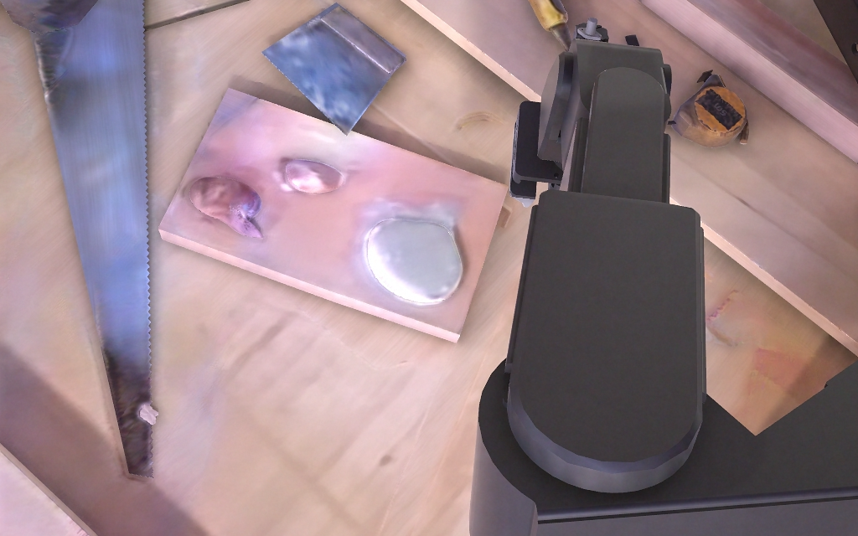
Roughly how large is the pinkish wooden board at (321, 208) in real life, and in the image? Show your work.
Real size ~ 27.0 cm
Edge pixels: (191, 163), (482, 265)
Apparent size = sqrt((482 - 191)**2 + (265 - 163)**2) = 308 px
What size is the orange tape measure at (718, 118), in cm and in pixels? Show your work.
Real size ~ 6.7 cm
Edge pixels: (689, 98), (748, 139)
Apparent size = sqrt((748 - 689)**2 + (139 - 98)**2) = 72 px
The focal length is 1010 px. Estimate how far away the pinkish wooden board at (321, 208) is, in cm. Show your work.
Depth = focal length * real size / apparent size = 1010 * 27.0 / 308 = 88.5 cm
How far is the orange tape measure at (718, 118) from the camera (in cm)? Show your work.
Depth = focal length * real size / apparent size = 1010 * 6.7 / 72 = 94.0 cm
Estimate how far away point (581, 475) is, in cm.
39.7
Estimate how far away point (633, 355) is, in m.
0.431
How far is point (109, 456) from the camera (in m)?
0.811
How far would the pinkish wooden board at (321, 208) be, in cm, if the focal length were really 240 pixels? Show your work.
Depth = focal length * real size / apparent size = 240 * 27.0 / 308 = 21.0 cm
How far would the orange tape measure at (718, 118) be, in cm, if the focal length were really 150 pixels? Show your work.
Depth = focal length * real size / apparent size = 150 * 6.7 / 72 = 14.0 cm
